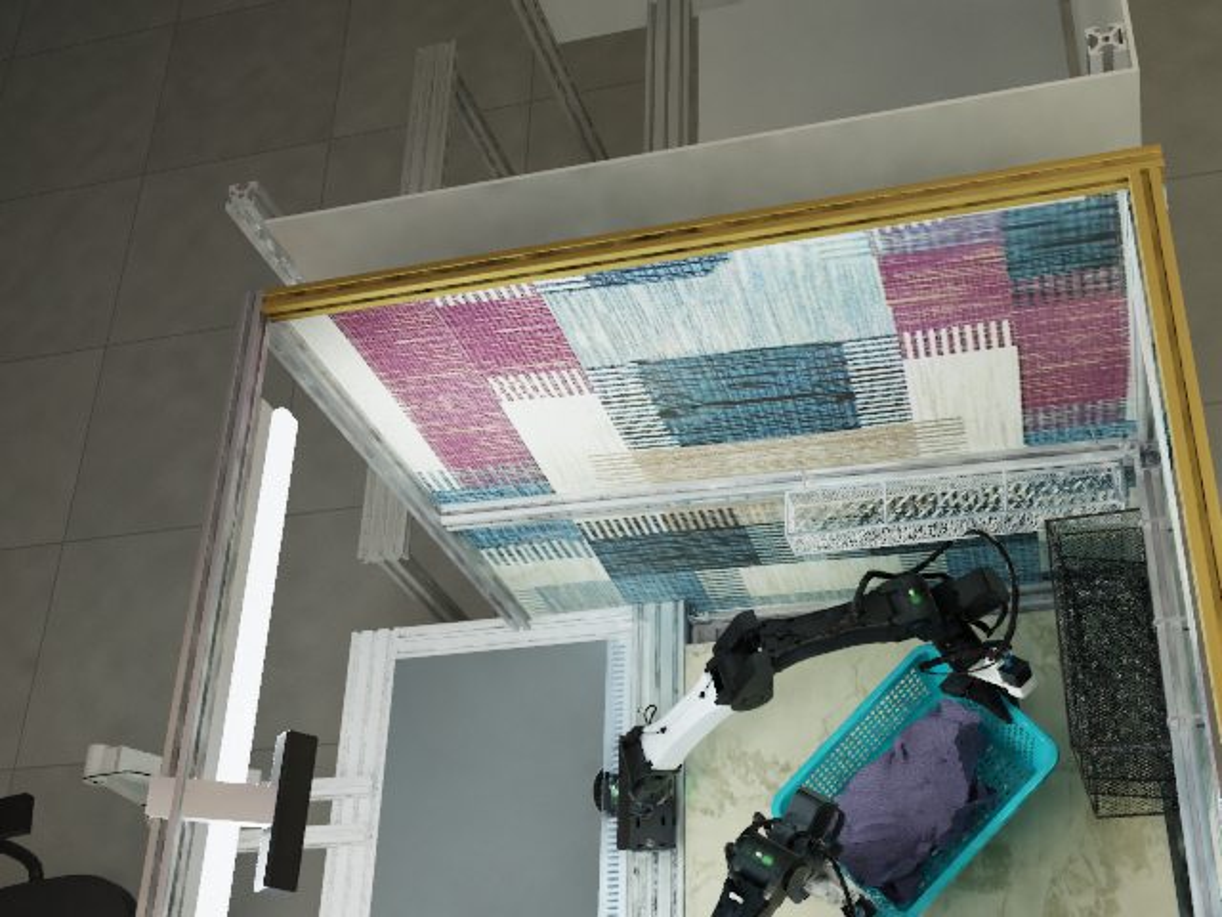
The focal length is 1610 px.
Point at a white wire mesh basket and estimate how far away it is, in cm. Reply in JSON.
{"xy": [1119, 480], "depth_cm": 214.9}
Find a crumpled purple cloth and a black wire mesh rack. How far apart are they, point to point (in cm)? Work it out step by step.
Crumpled purple cloth: at (896, 835), depth ≈ 228.7 cm
Black wire mesh rack: at (1083, 654), depth ≈ 216.7 cm
Offset across the image ≈ 35.7 cm
Depth offset = 228.7 − 216.7 = 12.0 cm
Straight-line distance = √(offset across the image² + depth offset²) = √(35.7² + 12.0²) = 37.7 cm
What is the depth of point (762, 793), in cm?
245.6
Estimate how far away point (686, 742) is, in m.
2.32
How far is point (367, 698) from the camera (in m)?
2.76
